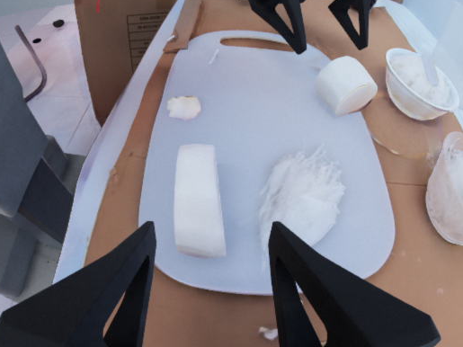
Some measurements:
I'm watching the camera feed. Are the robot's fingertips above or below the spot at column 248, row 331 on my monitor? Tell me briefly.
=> In the photo, the robot's fingertips are above the spot at column 248, row 331.
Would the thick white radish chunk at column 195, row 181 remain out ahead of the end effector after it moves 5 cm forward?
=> no
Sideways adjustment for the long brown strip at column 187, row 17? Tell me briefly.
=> My estimate is 3.8 cm to the left.
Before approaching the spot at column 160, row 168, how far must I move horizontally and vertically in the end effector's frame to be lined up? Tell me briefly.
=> You'd move 4.3 cm to the left and 2.5 cm down.
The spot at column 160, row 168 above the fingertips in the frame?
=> Yes.
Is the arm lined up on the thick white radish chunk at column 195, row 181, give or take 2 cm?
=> yes
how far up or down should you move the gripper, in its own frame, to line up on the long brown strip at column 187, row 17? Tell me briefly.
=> 9.7 cm up relative to the gripper axis.
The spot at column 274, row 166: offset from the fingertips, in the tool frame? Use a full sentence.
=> Move the gripper 4.9 cm to the right, 2.5 cm down and 10.1 cm forward.
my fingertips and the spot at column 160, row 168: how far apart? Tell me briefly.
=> Something like 11.2 cm.
